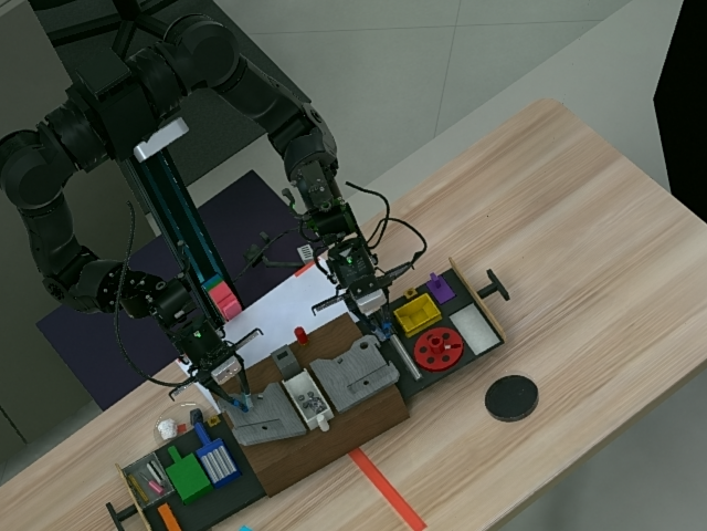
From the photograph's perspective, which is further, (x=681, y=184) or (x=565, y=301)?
(x=681, y=184)

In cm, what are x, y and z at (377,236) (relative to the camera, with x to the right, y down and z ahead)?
(3.9, -4.9, 322.6)

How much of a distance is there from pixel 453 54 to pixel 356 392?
166.7cm

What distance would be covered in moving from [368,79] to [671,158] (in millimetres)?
944

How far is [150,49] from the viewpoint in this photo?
9.465 feet

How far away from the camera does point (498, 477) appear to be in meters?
2.898

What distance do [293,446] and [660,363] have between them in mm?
570

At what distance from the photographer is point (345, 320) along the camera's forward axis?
9.977ft

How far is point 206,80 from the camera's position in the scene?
2.888 metres

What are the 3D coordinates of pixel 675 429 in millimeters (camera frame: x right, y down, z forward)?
(620, 316, 3734)

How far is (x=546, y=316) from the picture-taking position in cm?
304.6

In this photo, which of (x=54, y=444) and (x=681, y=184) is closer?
(x=681, y=184)

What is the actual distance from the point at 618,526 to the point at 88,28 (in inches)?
72.48

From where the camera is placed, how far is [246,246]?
3.578 meters

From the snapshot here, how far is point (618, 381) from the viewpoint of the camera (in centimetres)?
294.5

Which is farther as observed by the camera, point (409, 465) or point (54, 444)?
point (54, 444)

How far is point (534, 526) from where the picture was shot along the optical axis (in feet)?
12.097
